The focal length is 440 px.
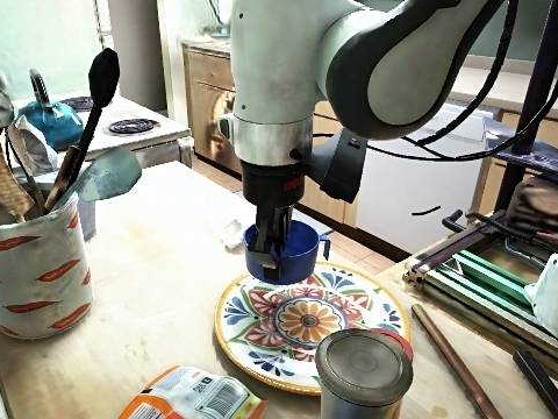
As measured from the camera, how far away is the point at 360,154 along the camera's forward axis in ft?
1.649

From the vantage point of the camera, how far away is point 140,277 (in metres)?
0.701

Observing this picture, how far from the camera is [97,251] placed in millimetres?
763

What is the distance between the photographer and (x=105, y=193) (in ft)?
1.686

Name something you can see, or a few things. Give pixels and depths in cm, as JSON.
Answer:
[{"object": "black utensil", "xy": [106, 70], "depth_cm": 53.8}]

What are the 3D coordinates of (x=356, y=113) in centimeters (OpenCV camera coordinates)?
(6.3, -7.9, 36.6)

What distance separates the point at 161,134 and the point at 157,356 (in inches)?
36.03

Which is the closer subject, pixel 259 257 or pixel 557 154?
pixel 259 257

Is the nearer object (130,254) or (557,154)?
(130,254)

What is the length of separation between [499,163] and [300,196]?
157.3cm

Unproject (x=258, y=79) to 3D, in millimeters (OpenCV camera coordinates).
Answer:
(-20, -124, 418)

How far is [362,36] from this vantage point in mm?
348

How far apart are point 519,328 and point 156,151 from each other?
3.479 ft

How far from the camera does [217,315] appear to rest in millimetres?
602

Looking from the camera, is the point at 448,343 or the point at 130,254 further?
the point at 130,254

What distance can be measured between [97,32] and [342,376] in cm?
199.7

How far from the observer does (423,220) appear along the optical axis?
7.055 ft

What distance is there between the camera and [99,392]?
1.646 ft
